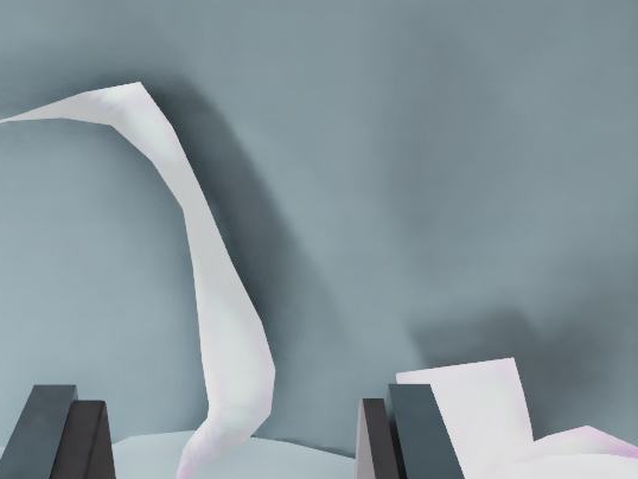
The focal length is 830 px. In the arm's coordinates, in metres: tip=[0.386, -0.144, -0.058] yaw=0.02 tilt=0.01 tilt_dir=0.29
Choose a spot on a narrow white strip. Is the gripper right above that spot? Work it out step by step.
Narrow white strip: pixel (237, 330)
Going straight down, the gripper lands at: (235, 346)
Gap right in the picture ≈ 0.000 m
Gap up in the picture ≈ 0.002 m
Picture right, in the arm's axes = (cos(yaw), sin(yaw)) = (cos(0.02), sin(0.02)) = (1.000, 0.020)
Picture up, in the arm's axes = (-sin(yaw), cos(yaw)) = (-0.020, 1.000)
Move = gap right × picture right + gap up × picture up = 0.000 × (1.000, 0.020) + 0.002 × (-0.020, 1.000) = (0.000, 0.002) m
Target = tip + move = (0.386, -0.144) + (0.000, 0.002) = (0.386, -0.142) m
Length of the move = √(0.000² + 0.002²) = 0.002 m
Lined up (within 0.02 m)? 0.002 < 0.02, so yes
